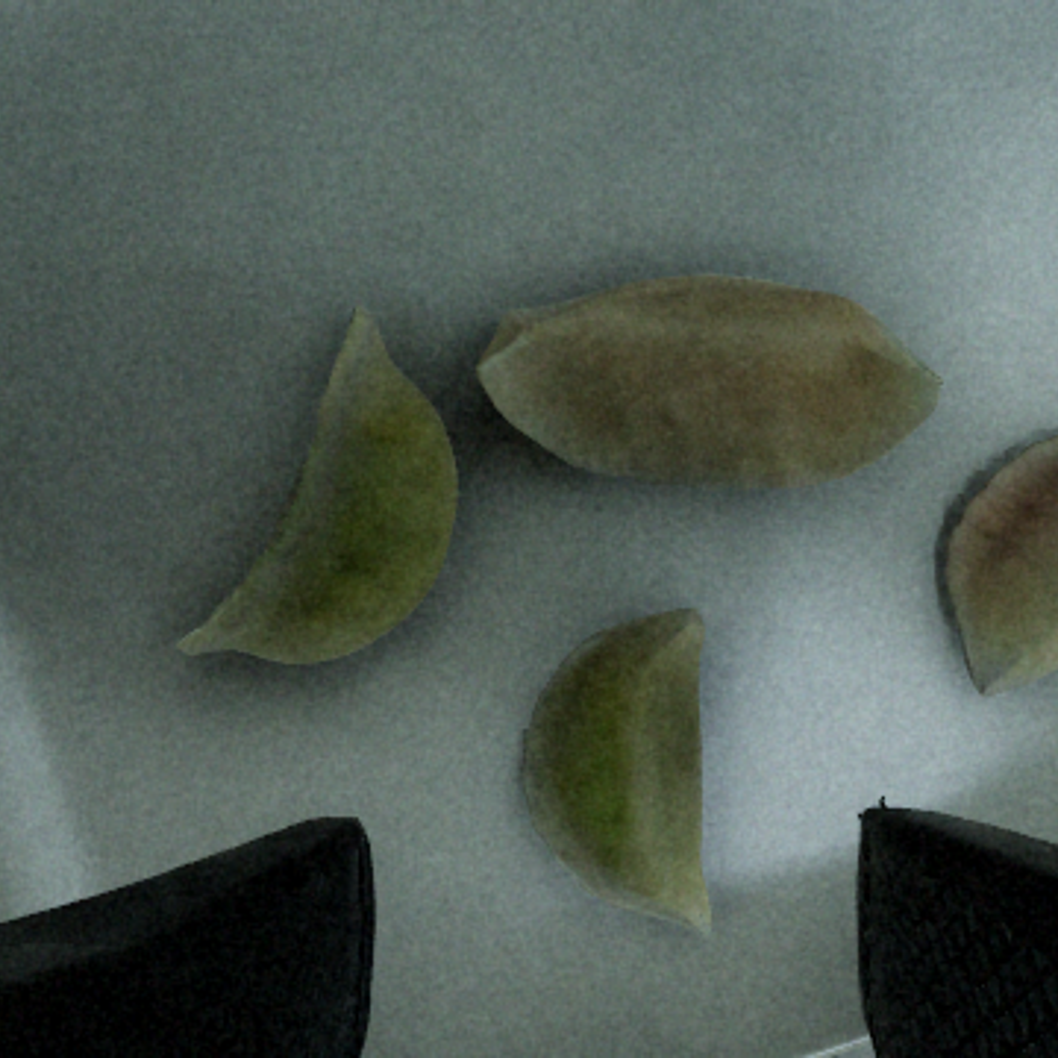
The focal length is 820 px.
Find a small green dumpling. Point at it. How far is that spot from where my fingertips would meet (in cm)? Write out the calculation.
Where the fingertips would meet: pixel (609, 907), depth ≈ 8.4 cm
Small green dumpling: pixel (615, 777), depth ≈ 11.7 cm
Forward = object depth - fingertip depth = 11.7 - 8.4 = 3.3 cm
Right of the fingertips ≈ 0.2 cm
Down from the fingertips ≈ -0.3 cm
Distance = √(forward² + right² + down²) = √(3.3² + 0.2² + (-0.3)²) = 3.3 cm
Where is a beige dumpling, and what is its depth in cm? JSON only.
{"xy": [1038, 601], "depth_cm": 11.9}
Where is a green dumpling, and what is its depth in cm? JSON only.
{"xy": [371, 459], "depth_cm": 11.1}
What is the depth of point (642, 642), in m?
0.13
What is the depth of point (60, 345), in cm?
13.7
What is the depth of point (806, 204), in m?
0.14
